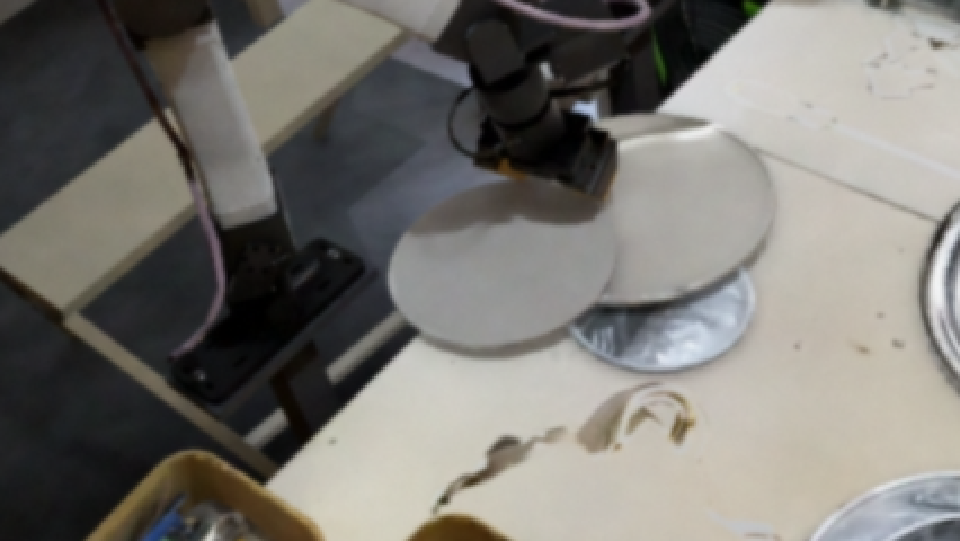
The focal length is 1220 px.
* **the light grey disc near x=505, y=231 - width:** 21.0 cm.
* **measured depth of the light grey disc near x=505, y=231:** 113.7 cm.
